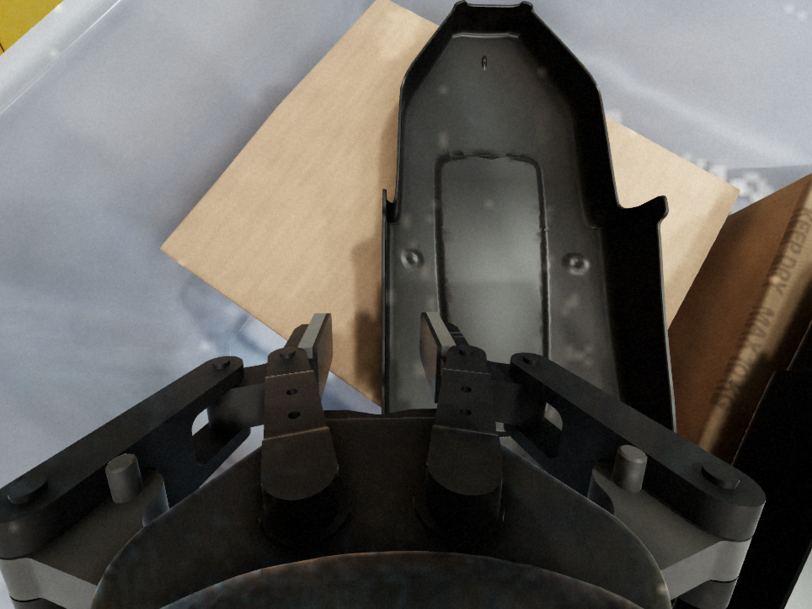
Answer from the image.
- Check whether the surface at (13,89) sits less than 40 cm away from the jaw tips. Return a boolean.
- true
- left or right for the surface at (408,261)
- right
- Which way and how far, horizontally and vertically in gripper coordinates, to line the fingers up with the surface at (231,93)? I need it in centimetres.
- left: 10.2 cm, up: 12.6 cm
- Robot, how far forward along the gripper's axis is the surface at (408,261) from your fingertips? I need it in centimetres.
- about 7.9 cm
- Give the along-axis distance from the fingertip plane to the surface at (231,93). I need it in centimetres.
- about 14.6 cm
